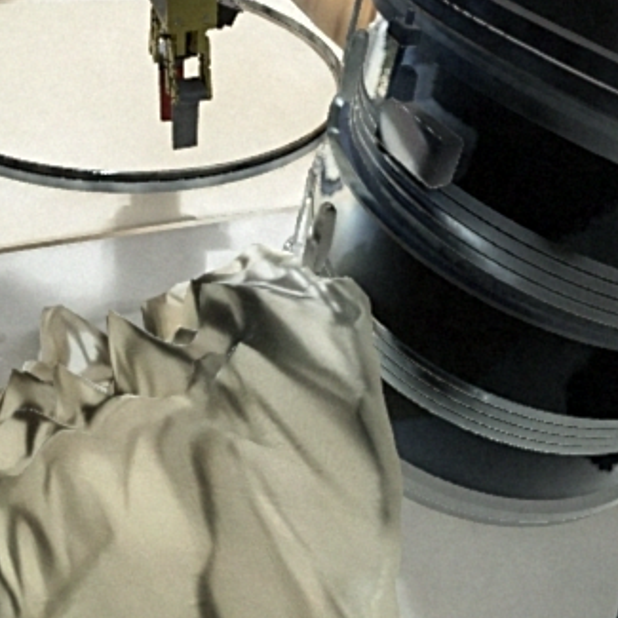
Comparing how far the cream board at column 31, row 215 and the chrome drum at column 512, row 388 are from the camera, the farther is the cream board.
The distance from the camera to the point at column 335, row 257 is 43.1 cm.
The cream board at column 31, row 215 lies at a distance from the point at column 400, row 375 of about 37.2 cm.
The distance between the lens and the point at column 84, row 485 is 34.6 cm.
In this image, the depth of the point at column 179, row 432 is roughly 35.9 cm.
